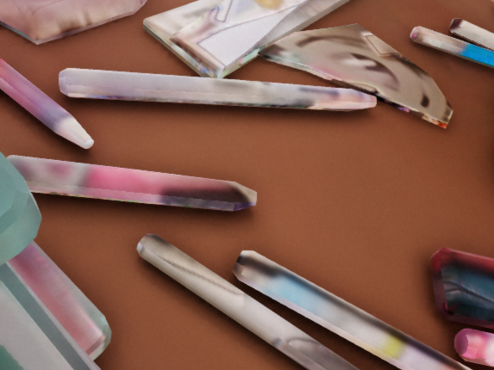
Of the two, the whitish pen @ (x=105, y=87) and the multicolored pen @ (x=414, y=360), the farther is the whitish pen.
Tip to tip, the whitish pen @ (x=105, y=87) measures about 14 centimeters.
Checking the dark blue red block against the grey protractor, the farther from the camera turns out to be the grey protractor.
The physical width of the whitish pen @ (x=105, y=87) comes out to 1 centimeter.
The depth of the pink pen @ (x=222, y=197) is 13 centimeters.
